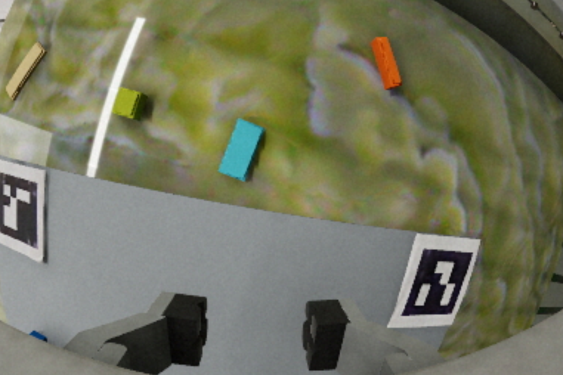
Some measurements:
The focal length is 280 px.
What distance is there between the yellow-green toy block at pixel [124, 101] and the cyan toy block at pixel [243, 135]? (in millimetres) 71 millimetres.
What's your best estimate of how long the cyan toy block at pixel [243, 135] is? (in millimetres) 32 millimetres.
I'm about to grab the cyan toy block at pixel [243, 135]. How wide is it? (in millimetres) 16 millimetres.
